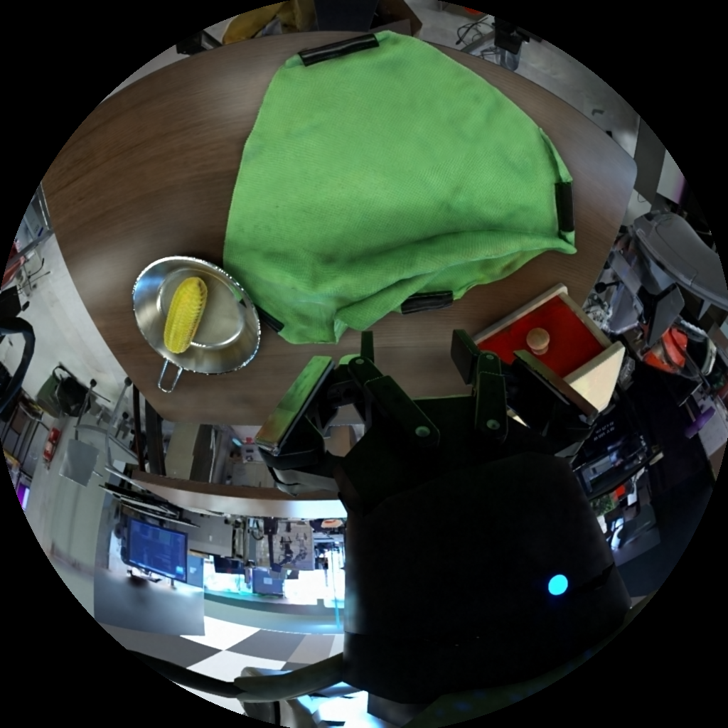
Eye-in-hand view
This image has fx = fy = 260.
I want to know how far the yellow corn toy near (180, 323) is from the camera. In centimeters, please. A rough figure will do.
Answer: 18 centimetres
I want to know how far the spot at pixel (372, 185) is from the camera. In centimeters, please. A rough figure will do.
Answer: 15 centimetres
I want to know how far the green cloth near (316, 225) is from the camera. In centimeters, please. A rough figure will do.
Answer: 17 centimetres
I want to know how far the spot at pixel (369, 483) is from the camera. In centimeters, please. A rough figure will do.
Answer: 7 centimetres
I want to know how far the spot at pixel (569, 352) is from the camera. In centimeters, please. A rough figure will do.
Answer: 19 centimetres
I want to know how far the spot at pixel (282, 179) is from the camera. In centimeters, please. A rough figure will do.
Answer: 14 centimetres
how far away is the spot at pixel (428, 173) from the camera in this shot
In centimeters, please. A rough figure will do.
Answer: 14 centimetres
